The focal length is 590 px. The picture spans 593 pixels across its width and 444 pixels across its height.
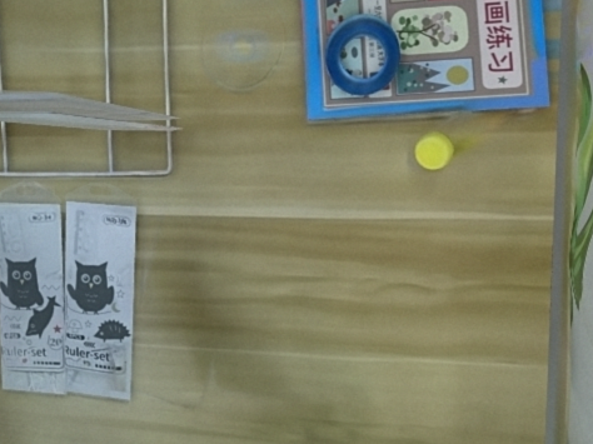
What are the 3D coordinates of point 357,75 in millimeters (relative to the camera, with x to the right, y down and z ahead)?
(57, -137, 562)

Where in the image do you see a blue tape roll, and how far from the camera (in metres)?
(335, 69), 0.557 metres

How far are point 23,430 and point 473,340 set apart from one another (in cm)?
50.4

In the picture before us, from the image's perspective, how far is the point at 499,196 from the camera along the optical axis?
56.0cm

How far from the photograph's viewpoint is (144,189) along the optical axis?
0.613m

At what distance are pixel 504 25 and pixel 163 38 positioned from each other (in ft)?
1.062

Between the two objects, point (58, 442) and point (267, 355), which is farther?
point (58, 442)

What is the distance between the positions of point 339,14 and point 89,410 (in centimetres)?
49.2

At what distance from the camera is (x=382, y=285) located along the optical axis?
58.6 cm

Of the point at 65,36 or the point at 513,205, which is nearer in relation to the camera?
the point at 513,205

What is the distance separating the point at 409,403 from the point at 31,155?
469 millimetres

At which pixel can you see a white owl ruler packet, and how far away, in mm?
[104, 268], 624 mm

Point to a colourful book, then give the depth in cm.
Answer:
(467, 63), 54.6 cm

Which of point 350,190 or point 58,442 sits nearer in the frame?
point 350,190

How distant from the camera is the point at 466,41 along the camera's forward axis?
545mm

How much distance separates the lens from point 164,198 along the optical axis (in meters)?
0.610

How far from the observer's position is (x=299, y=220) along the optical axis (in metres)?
0.591

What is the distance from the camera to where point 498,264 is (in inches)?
22.32

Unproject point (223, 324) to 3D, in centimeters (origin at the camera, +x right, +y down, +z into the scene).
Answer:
(-7.6, 10.7, 61.5)

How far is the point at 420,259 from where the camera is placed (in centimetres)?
57.7
